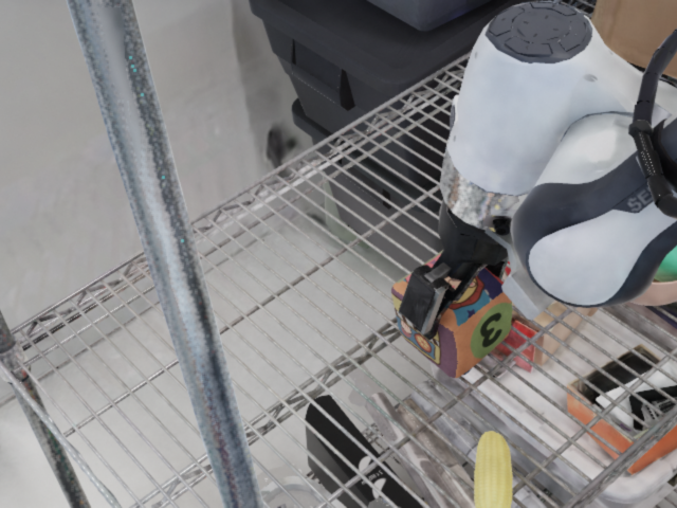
How far does point <580, 77> sit from the yellow toy corn at <489, 460>?
[A] 13.9 inches
[B] 7.6 inches
-> A
Say the depth of the yellow toy corn at <489, 460>.
[A] 35.8 inches
[B] 20.6 inches
-> A
Estimate how far from the lens point <224, 497> is.
[A] 22.8 inches
[B] 40.3 inches
[C] 71.2 inches
[D] 12.9 inches
-> A
Tell me which of point <580, 215> and point <191, 352> sits nearer to the lens.
[A] point <580, 215>
[B] point <191, 352>
-> B
What's the range from the camera to point <123, 76>?
[A] 15.1 inches
[B] 6.9 inches
-> A
Next, the distance between point <224, 497> and point <191, 352>.
[A] 7.6 inches
[B] 2.0 inches
[C] 3.1 inches
[D] 4.9 inches
-> D
distance from camera to point <580, 77>?
[A] 15.5 inches
[B] 93.8 inches
[C] 28.2 inches
[D] 51.4 inches
-> C
If I'm looking through this camera, how far away is point <396, 232>?
[A] 38.3 inches
[B] 78.7 inches
[C] 112.9 inches
[D] 54.9 inches
-> B
